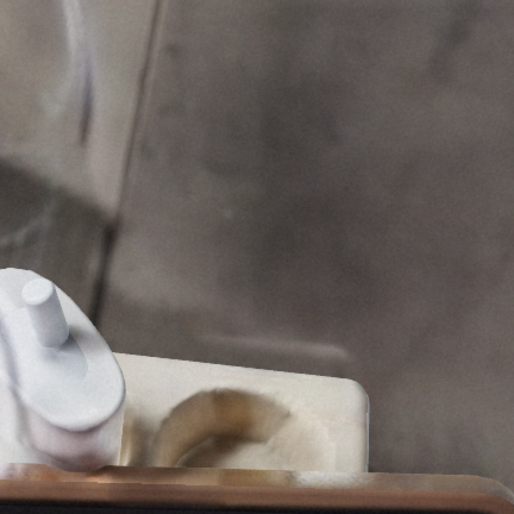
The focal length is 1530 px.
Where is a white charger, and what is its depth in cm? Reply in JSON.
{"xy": [39, 356], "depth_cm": 32.3}
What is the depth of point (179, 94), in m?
0.491
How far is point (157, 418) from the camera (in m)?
0.371
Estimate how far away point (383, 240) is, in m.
0.463
